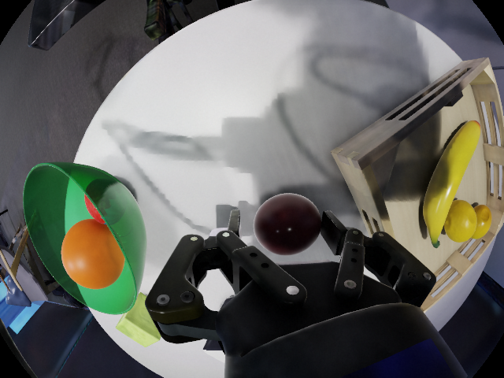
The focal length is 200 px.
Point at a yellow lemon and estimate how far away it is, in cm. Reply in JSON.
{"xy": [458, 214], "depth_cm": 15.4}
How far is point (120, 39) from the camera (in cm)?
71.7
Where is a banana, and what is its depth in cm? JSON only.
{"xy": [468, 142], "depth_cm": 12.8}
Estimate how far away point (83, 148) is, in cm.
17.0
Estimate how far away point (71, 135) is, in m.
0.86
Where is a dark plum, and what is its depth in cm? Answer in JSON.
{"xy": [273, 227], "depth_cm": 14.3}
